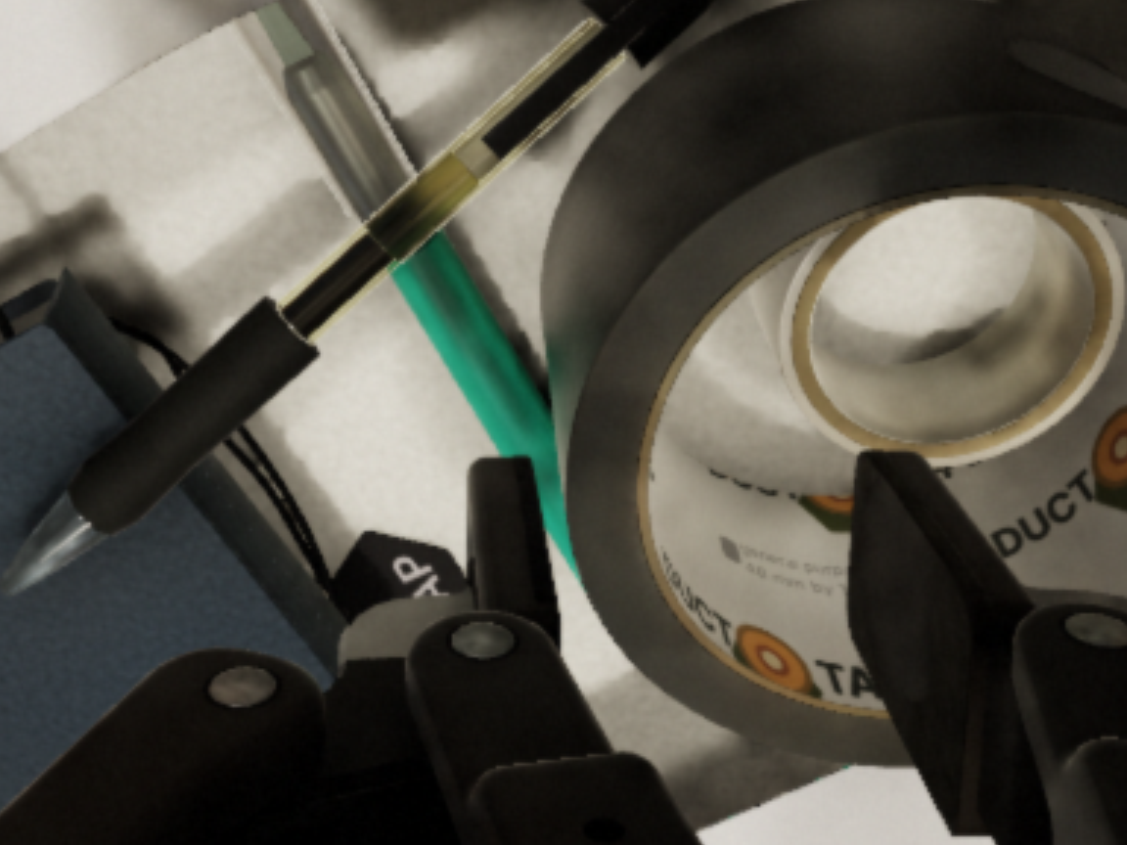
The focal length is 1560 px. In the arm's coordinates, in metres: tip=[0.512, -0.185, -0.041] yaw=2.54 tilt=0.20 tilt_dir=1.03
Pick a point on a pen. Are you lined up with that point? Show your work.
Pen: pixel (212, 388)
Spot straight below the gripper: (648, 396)
Error right in the picture ≈ -0.056 m
Error up in the picture ≈ -0.008 m
Picture right, in the arm's axes = (cos(yaw), sin(yaw)) = (cos(2.54), sin(2.54)) = (-0.824, 0.566)
Picture up, in the arm's axes = (-sin(yaw), cos(yaw)) = (-0.566, -0.824)
Move = error right × picture right + error up × picture up = -0.056 × (-0.824, 0.566) + (-0.008) × (-0.566, -0.824) = (0.051, -0.025) m
New position = tip + move = (0.512, -0.185) + (0.051, -0.025) = (0.563, -0.210) m
Distance to move = √(0.051² + (-0.025)²) = 0.057 m
Lined up (within 0.02 m)? 0.057 ≥ 0.02, so no
